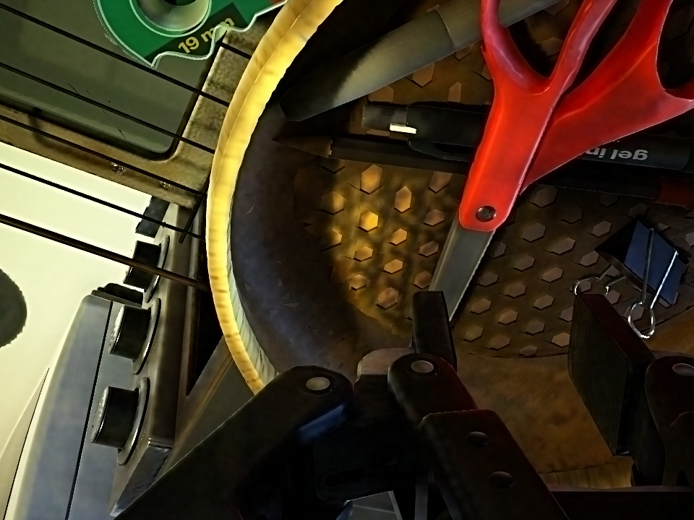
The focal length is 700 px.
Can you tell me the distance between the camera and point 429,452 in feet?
0.319

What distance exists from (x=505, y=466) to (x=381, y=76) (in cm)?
12.9

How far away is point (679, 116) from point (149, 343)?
11.42 inches

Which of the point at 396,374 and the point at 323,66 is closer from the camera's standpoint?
the point at 396,374

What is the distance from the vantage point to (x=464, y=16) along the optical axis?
0.186 meters

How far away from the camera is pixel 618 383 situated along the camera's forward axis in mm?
136

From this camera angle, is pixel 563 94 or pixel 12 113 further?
pixel 12 113

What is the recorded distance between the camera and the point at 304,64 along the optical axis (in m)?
0.200

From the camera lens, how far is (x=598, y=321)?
0.487 feet

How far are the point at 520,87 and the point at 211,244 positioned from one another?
0.313 feet

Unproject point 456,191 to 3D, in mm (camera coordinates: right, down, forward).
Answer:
(38, -23, 239)

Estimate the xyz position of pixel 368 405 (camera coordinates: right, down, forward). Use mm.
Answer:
(4, 25, 122)

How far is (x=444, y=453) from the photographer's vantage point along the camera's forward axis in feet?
0.303

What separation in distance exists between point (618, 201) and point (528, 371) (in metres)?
0.091

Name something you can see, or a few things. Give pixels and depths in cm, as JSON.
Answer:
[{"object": "grey marker", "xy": [442, 29], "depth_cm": 18.7}, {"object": "wire rack", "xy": [82, 245], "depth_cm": 36.8}, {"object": "binder clip", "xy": [647, 266], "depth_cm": 25.3}, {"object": "gel pen", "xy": [684, 155], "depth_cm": 21.4}, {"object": "red handled scissors", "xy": [583, 122], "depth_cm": 19.9}, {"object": "pencil", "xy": [637, 186], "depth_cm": 23.6}]

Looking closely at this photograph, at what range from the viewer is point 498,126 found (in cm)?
20.3

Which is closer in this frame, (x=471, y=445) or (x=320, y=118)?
(x=471, y=445)

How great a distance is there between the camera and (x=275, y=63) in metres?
0.153
